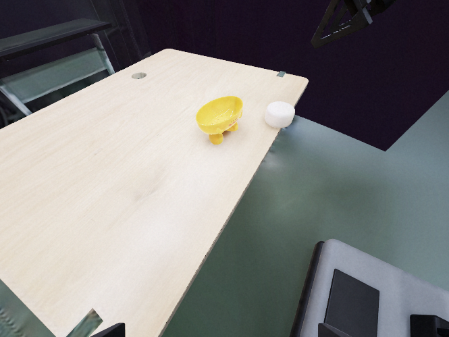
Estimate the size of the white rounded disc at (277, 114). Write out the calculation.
Actual size ≈ 6.3 cm
Edge pixels: (266, 112), (293, 117)
Apparent size = √((293 - 266)² + (117 - 112)²) = 27 px
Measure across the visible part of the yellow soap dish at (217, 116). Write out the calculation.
Actual size ≈ 8.4 cm
Edge pixels: (210, 101), (234, 130)
Apparent size = √((234 - 210)² + (130 - 101)²) = 38 px
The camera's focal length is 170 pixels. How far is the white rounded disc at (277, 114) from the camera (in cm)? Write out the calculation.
Depth = focal length × actual size / apparent size = 170 × 6.3 / 27 = 39.7 cm
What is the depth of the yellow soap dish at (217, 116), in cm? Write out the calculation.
Depth = focal length × actual size / apparent size = 170 × 8.4 / 38 = 37.6 cm
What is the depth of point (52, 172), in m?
0.34
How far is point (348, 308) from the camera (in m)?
0.57
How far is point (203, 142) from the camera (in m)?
0.39
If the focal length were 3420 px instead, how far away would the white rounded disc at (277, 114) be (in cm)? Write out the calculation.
Depth = focal length × actual size / apparent size = 3420 × 6.3 / 27 = 798.0 cm
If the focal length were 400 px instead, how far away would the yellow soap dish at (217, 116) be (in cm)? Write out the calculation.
Depth = focal length × actual size / apparent size = 400 × 8.4 / 38 = 88.4 cm
